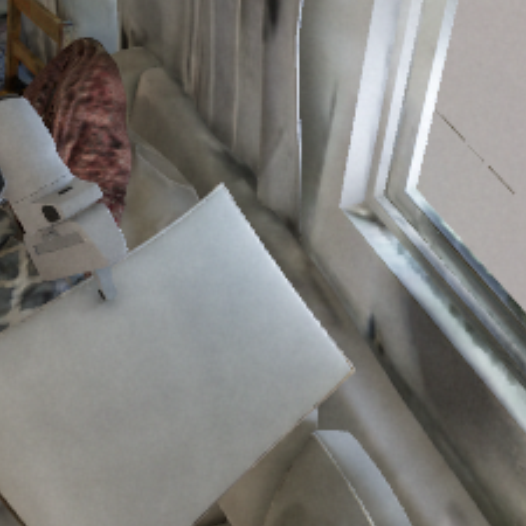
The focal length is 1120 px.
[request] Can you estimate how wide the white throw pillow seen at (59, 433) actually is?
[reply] 0.33 m.
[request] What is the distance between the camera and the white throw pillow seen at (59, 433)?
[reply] 1.34 m.
